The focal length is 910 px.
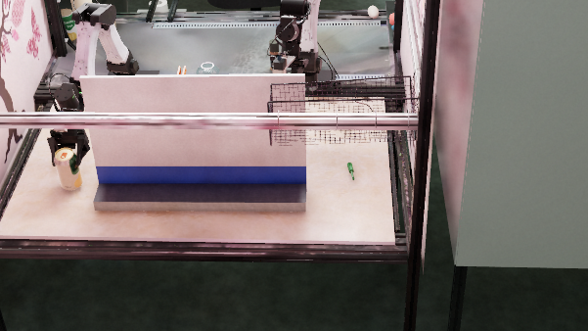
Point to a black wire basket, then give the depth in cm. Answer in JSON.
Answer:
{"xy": [411, 95], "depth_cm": 232.7}

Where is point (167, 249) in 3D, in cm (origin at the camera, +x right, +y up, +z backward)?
(-34.2, -22.7, -246.4)

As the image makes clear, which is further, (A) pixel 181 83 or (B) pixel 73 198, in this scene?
(B) pixel 73 198

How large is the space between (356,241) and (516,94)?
0.60 m

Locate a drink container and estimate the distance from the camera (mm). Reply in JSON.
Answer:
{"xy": [73, 177], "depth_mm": 2605}

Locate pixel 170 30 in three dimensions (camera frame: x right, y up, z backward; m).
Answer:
(-0.462, 0.504, -3.385)

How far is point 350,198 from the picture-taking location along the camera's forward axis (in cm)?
258.9

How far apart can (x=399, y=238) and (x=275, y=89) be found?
0.52m

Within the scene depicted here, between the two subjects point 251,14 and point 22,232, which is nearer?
point 22,232

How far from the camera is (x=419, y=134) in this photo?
2187 mm

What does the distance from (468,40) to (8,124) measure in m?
1.13

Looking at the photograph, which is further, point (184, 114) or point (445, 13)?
point (445, 13)

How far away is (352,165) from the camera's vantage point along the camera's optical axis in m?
2.71

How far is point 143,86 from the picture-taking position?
2404mm

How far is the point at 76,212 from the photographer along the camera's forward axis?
2.56 metres

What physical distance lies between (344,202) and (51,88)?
116.0cm

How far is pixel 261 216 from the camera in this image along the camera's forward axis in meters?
2.53

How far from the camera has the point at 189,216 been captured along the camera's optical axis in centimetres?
253.7

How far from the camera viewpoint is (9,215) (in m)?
2.55
